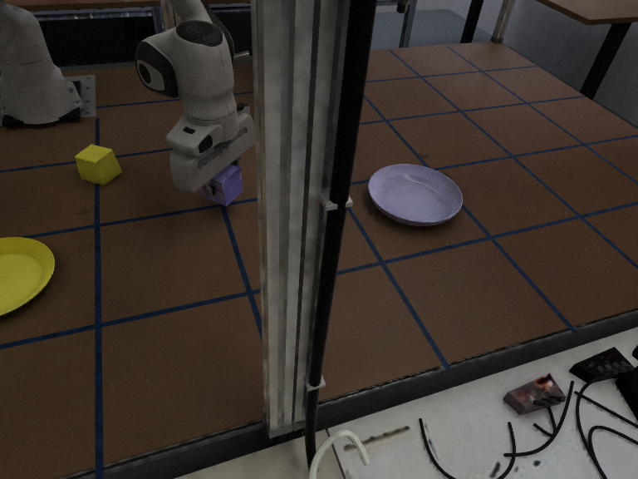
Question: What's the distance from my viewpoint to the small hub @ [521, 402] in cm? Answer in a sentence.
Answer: The camera sees the small hub @ [521, 402] at a depth of 72.2 cm.

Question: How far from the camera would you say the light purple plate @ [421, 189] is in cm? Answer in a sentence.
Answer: The depth of the light purple plate @ [421, 189] is 103.7 cm.

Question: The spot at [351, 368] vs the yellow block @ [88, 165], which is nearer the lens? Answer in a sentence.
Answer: Between the spot at [351, 368] and the yellow block @ [88, 165], the one more in the foreground is the spot at [351, 368].

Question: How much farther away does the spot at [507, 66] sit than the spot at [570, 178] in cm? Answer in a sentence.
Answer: Along the depth axis, the spot at [507, 66] lies beyond the spot at [570, 178] by 49.0 cm.

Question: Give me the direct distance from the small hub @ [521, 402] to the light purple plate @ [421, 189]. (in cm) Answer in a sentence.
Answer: The small hub @ [521, 402] and the light purple plate @ [421, 189] sit about 49.4 cm from each other.

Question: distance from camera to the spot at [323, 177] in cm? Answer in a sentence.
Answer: The estimated depth of the spot at [323, 177] from the camera is 35.1 cm.

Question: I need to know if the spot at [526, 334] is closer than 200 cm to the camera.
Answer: yes

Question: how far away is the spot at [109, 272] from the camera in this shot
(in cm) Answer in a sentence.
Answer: The spot at [109, 272] is at a depth of 80.4 cm.

